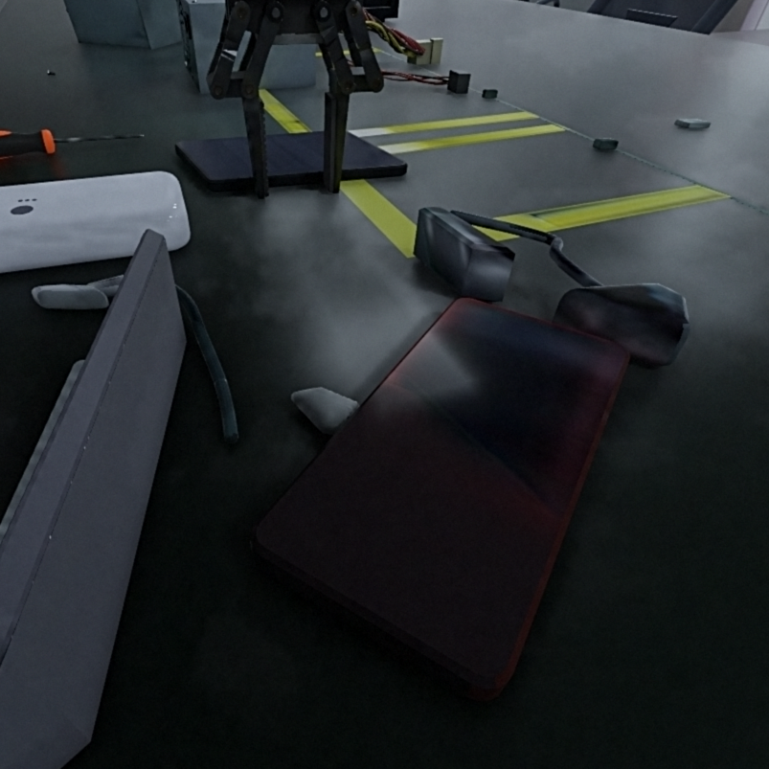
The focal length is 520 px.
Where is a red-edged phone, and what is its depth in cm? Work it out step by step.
Position in the image: (404, 501)
Opposite edges: (328, 440), (566, 529)
Apparent size = sqrt((566 - 328)^2 + (529 - 440)^2) = 254 px
Physical size ≈ 8.1 cm
Distance from the camera = focal length * physical size / apparent size = 520 * 8.1 / 254 = 16.6 cm
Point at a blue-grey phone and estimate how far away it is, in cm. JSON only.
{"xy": [228, 167], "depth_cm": 40.3}
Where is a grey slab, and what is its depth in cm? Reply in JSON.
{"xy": [28, 550], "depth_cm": 10.4}
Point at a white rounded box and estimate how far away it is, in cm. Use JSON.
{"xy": [76, 229], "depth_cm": 29.4}
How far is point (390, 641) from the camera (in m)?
0.141
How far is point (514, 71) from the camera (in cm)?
70.4
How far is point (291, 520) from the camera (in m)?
0.163
